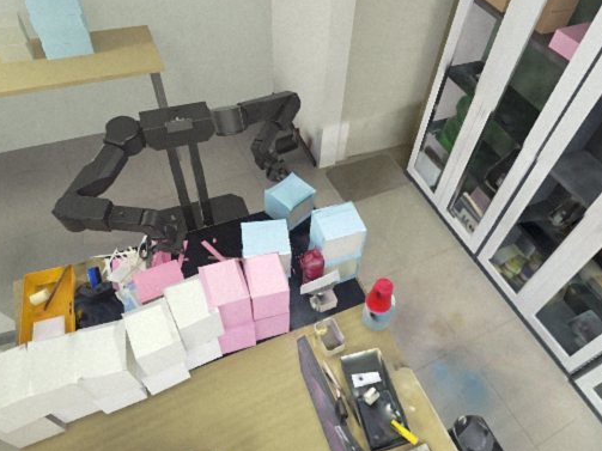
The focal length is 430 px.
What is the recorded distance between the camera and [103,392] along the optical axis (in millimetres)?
1272

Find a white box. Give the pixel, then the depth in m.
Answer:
(103, 378), 1.198 m

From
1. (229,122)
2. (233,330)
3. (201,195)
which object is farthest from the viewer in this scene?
(201,195)

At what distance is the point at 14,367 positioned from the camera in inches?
46.91

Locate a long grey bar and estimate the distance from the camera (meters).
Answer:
(318,394), 1.458 meters

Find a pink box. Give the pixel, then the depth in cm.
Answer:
(262, 270), 140.0 cm

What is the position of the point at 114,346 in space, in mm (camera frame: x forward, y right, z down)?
(1233, -518, 337)

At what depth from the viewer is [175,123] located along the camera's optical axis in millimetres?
1624

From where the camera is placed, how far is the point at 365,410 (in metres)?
1.41

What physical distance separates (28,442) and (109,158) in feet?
3.09

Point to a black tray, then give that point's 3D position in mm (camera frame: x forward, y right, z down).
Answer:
(372,371), at (1511, 257, 521)

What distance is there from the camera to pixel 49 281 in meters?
1.71

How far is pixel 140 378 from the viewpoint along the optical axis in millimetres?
1333

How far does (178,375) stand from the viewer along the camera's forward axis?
1437 mm

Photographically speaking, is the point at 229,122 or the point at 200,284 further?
the point at 229,122

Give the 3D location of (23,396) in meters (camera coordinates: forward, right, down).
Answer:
(1.141, -0.703, 0.435)

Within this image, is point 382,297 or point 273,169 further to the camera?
point 273,169

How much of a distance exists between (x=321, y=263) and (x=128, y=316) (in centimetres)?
64.9

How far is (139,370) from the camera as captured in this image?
1.35 meters

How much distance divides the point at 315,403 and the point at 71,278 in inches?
41.43

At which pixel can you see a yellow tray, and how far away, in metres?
(64, 290), 1.688 metres

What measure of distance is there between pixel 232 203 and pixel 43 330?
4.394ft
